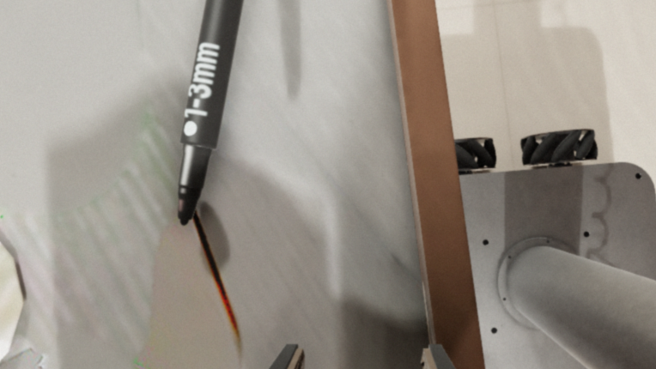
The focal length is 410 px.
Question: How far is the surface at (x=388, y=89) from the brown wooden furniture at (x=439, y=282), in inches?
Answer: 3.5 inches

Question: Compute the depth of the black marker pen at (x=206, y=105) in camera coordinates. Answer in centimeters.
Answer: 18.2 centimeters

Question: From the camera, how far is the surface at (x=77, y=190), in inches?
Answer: 8.1 inches

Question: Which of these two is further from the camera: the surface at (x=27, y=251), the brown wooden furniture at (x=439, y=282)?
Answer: the surface at (x=27, y=251)

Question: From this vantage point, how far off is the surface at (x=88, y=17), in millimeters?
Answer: 206 millimeters

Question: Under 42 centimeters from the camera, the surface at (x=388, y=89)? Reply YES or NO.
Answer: YES

